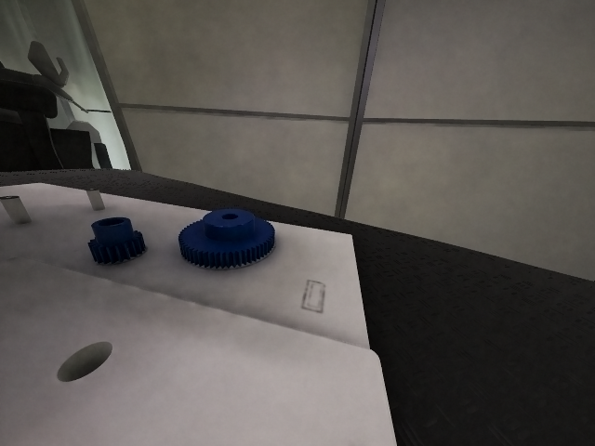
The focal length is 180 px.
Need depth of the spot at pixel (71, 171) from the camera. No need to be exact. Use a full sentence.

The spot at pixel (71, 171) is at a depth of 30 centimetres.

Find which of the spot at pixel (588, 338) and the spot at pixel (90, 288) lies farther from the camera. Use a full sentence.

Ranking the spot at pixel (588, 338) and the spot at pixel (90, 288) by depth, the farther comes out as the spot at pixel (588, 338).

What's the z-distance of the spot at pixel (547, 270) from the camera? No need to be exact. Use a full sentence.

In this image, the depth of the spot at pixel (547, 270) is roughly 14 centimetres.

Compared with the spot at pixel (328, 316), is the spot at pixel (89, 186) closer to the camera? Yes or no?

no

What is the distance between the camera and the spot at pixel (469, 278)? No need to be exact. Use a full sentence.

Along the camera's viewing axis, the spot at pixel (469, 278) is 12 centimetres out.

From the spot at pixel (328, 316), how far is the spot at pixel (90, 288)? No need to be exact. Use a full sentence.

Measured point to point, the spot at pixel (328, 316) and the spot at pixel (90, 288) are 9 centimetres apart.

